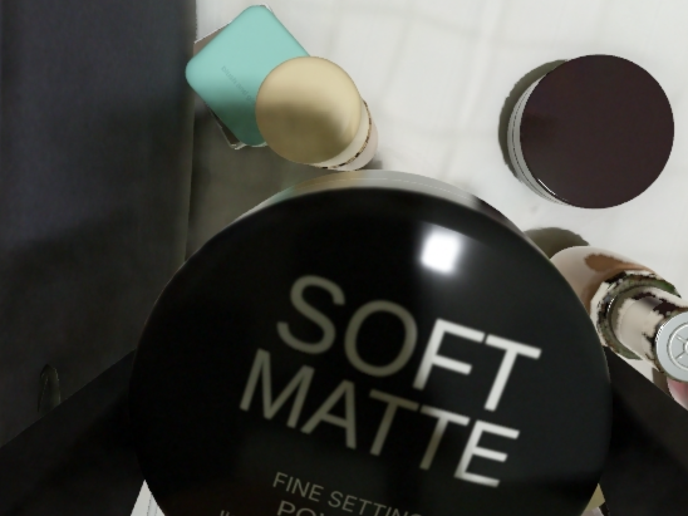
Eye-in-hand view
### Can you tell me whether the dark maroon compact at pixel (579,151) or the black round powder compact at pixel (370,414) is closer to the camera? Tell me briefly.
The black round powder compact is nearer.

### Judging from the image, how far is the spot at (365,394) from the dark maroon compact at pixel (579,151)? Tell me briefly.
Roughly 8.6 inches in a straight line.

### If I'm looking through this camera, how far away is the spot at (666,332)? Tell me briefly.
6.9 inches from the camera.

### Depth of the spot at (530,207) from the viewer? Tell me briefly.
Approximately 11.9 inches.

